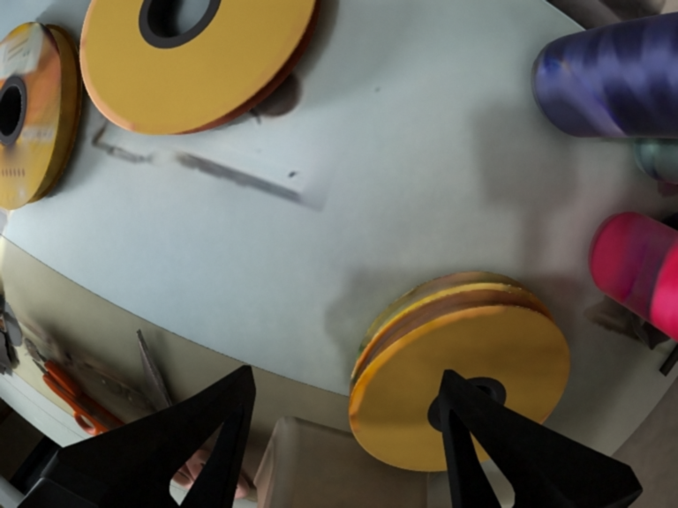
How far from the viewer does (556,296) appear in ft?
0.506

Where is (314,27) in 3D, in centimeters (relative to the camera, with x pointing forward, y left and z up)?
(11.4, 1.0, 9.6)

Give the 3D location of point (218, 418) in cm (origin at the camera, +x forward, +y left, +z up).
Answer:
(7.9, 3.4, -4.6)

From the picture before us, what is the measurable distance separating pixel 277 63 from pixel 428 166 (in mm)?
77

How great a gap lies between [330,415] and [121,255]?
0.520 ft

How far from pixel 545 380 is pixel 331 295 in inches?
4.81

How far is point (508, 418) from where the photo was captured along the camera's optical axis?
0.214 feet

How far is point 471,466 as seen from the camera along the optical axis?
0.082 m

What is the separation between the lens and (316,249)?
5.94 inches

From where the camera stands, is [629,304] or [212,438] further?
[212,438]

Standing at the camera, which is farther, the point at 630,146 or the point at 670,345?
the point at 670,345

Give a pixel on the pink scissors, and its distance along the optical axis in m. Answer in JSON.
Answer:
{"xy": [150, 377], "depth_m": 0.176}

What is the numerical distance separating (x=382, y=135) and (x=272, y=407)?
0.555ft

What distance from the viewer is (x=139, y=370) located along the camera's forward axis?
0.185m

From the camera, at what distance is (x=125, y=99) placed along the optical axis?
11.2 cm

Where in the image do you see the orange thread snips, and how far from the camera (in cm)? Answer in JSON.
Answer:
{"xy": [79, 404], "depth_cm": 19.1}

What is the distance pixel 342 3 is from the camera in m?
0.112

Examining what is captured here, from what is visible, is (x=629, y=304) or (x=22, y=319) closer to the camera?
(x=629, y=304)

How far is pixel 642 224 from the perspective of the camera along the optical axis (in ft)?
0.361
